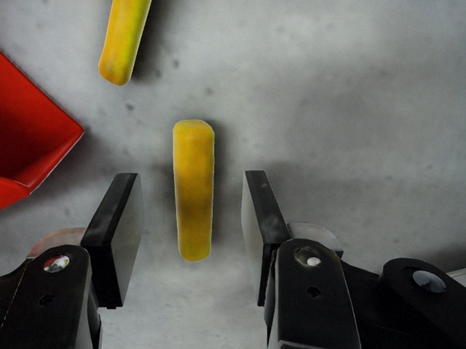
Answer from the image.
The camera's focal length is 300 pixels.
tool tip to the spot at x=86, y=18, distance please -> My estimate: 62 millimetres.
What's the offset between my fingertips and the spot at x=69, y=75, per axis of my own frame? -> Looks like 39 millimetres to the left, 36 millimetres up and 12 millimetres forward.
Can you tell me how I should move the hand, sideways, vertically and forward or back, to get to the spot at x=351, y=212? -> 64 millimetres to the right, 17 millimetres down and 12 millimetres forward from the fingertips.
